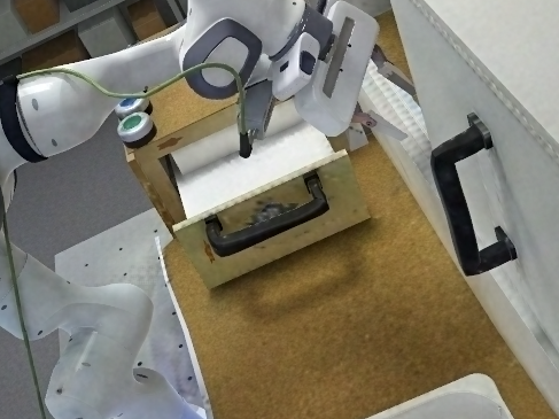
Estimate how far from the lens point (385, 303) is. I need it in meters. Answer in JSON.
=> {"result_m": 1.41}
Is it point (510, 264) or the button at (127, 137) that's closer to the camera? Answer in JSON.
=> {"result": "point (510, 264)"}
Do you think point (476, 198) or point (323, 207) is closer to the camera? Answer in JSON.
=> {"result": "point (476, 198)"}
So how far away from us is point (536, 141) in this picture, in meters? Answer in JSON.
=> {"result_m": 0.70}
How much is the distance from the button at (127, 137) to point (510, 264), in meters? Answer in JSON.
=> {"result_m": 0.83}
